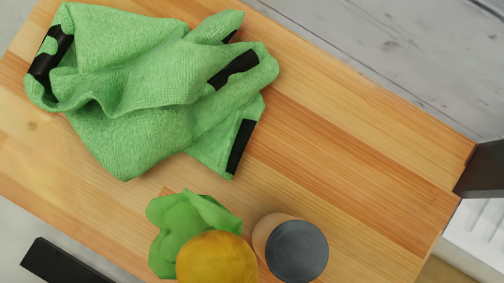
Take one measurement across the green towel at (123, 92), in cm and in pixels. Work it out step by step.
Actual size ≈ 18.6 cm
Endpoints: (24, 88), (263, 99)
Size in the image = √((263 − 24)² + (99 − 88)²) = 239 px
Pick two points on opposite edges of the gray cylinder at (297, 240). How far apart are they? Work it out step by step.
Actual size ≈ 4.3 cm
Endpoints: (267, 266), (316, 225)
Size in the image = √((316 − 267)² + (266 − 225)²) = 64 px
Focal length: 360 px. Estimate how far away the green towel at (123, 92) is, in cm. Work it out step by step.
Depth = focal length × actual size / size in the image = 360 × 18.6 / 239 = 28.0 cm
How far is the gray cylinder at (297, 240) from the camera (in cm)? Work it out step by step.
Depth = focal length × actual size / size in the image = 360 × 4.3 / 64 = 24.2 cm
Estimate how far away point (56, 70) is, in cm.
27.8
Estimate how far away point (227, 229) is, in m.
0.188
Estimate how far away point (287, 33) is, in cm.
30.5
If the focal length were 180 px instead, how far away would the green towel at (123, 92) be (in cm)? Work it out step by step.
Depth = focal length × actual size / size in the image = 180 × 18.6 / 239 = 14.0 cm
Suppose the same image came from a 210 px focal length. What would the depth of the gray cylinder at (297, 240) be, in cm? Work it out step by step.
Depth = focal length × actual size / size in the image = 210 × 4.3 / 64 = 14.1 cm
